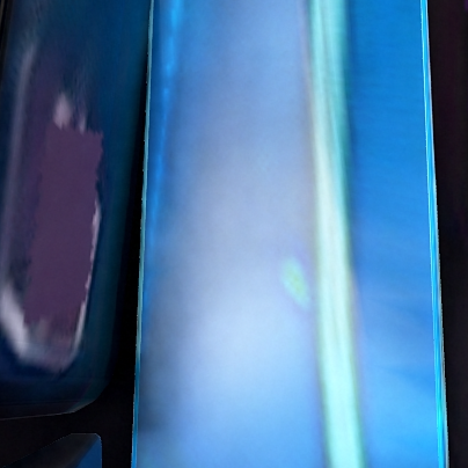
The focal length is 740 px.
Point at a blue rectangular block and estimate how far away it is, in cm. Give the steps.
Pixel: (255, 0)
Edge pixels: (141, 212), (436, 212)
Apparent size = 436 - 141 = 295 px
True size ≈ 5.1 cm
Distance from the camera = focal length × true size / apparent size = 740 × 5.1 / 295 = 12.8 cm
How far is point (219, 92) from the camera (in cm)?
13.6
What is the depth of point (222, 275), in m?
0.13
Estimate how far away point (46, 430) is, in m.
0.13
